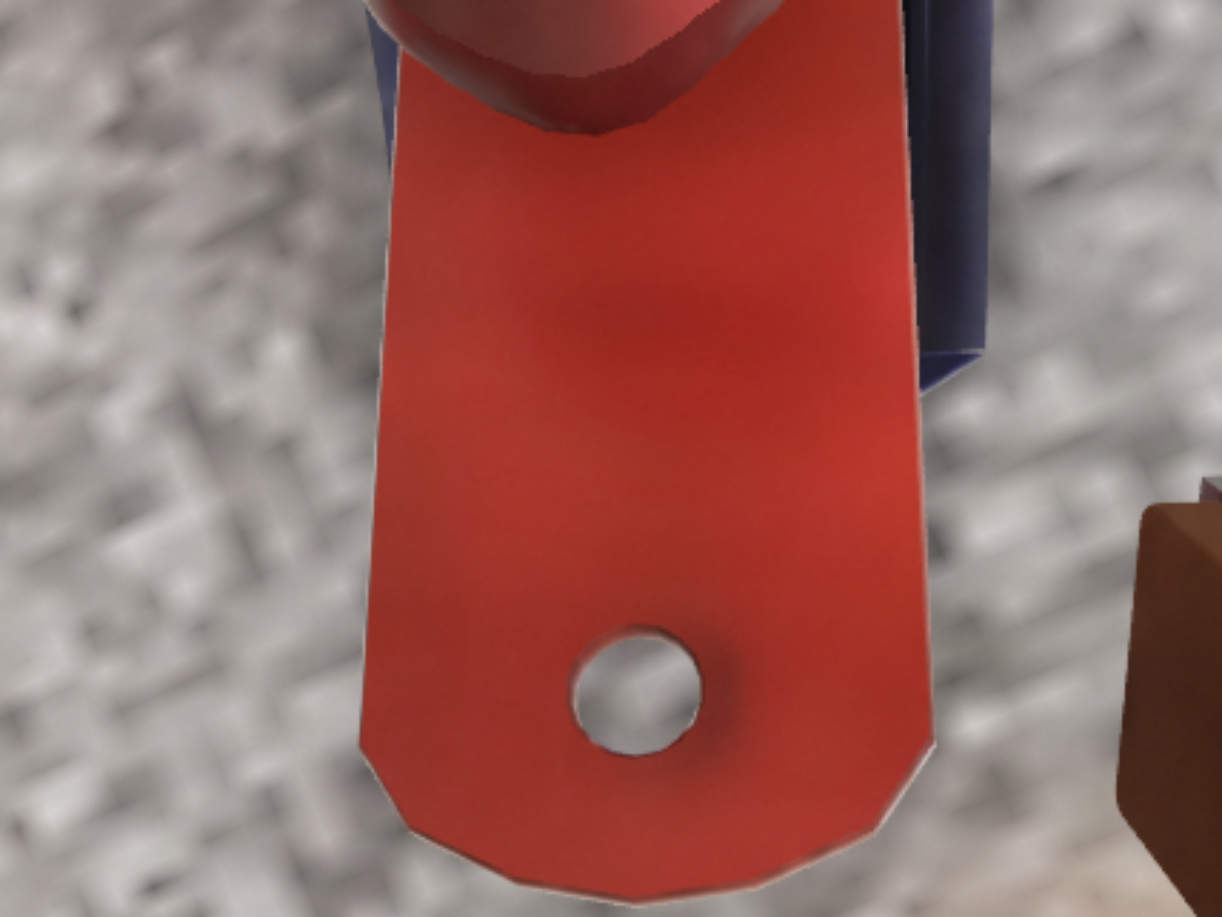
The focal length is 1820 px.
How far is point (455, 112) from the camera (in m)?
0.113
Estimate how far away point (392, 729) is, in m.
0.101
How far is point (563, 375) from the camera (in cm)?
10.5
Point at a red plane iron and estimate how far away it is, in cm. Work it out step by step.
Position in the image: (743, 389)
Edges: (374, 465), (921, 440)
Size in pixels = √((921 − 374)² + (465 − 440)²) = 548 px
Real size ≈ 3.1 cm
Depth = focal length × real size / size in pixels = 1820 × 3.1 / 548 = 10.3 cm
